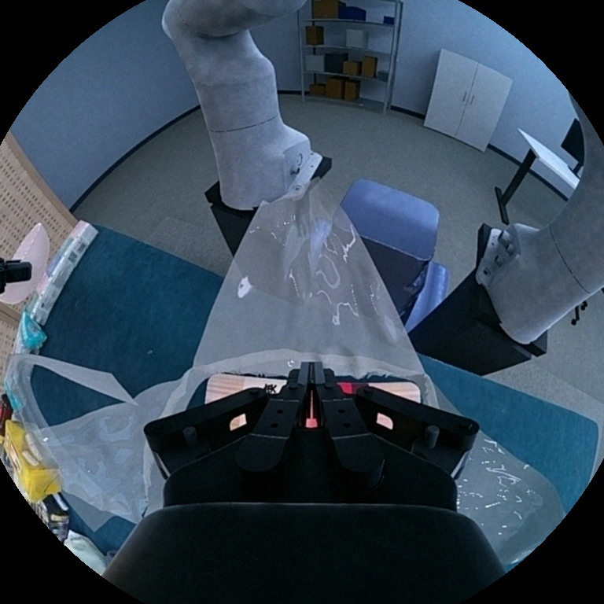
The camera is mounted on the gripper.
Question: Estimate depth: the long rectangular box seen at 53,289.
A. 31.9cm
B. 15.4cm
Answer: A.

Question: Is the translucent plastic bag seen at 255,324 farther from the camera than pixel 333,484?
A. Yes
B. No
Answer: A.

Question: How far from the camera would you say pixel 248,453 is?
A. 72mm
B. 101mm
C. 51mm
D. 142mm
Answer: C.

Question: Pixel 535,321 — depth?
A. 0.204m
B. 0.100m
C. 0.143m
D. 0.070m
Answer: A.

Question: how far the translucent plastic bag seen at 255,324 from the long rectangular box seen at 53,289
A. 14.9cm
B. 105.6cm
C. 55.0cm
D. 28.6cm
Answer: C.

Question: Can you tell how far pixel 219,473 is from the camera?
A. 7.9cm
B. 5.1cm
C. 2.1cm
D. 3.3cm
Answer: B.

